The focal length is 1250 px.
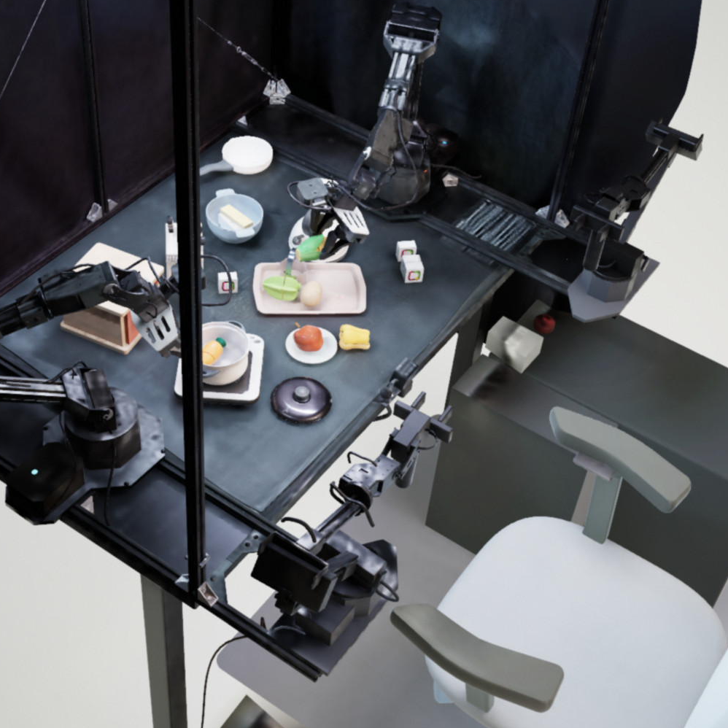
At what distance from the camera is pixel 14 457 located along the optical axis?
2151mm

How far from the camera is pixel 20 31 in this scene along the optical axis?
2164mm

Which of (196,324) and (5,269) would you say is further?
(5,269)

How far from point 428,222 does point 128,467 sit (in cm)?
90.2

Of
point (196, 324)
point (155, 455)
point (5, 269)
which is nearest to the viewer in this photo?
point (196, 324)

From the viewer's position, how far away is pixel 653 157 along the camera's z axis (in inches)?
94.13

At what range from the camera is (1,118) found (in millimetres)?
2226

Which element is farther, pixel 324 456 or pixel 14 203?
pixel 14 203

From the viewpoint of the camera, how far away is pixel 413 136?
2.631 m

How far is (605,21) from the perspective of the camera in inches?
93.89

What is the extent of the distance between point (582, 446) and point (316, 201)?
0.696 m

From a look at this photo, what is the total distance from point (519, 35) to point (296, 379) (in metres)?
0.841

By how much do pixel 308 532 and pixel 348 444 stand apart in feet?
1.918

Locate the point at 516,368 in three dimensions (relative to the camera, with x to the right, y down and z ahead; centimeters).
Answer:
(33.7, 0.9, 274.5)

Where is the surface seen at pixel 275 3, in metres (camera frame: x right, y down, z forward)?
(-0.198, -0.807, 2.784)

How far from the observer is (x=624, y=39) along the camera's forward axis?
7.831 feet

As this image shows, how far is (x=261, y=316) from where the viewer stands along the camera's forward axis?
8.004ft
